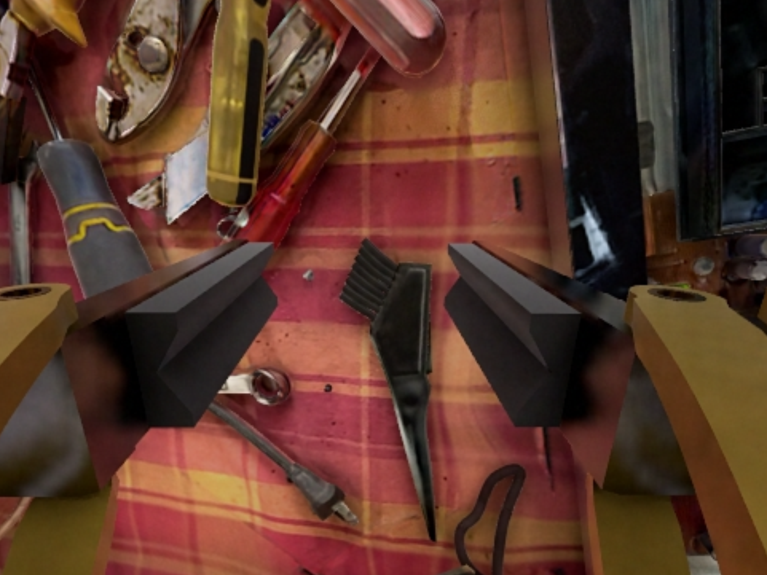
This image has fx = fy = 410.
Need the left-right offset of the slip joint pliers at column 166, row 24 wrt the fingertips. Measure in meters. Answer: Left 0.090 meters.
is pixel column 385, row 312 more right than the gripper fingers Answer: Yep.
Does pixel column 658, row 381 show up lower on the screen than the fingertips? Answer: Yep.
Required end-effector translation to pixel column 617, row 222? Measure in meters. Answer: Right 0.092 meters, up 0.013 meters, forward 0.021 meters.
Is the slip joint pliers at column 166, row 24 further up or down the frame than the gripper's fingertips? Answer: Up.
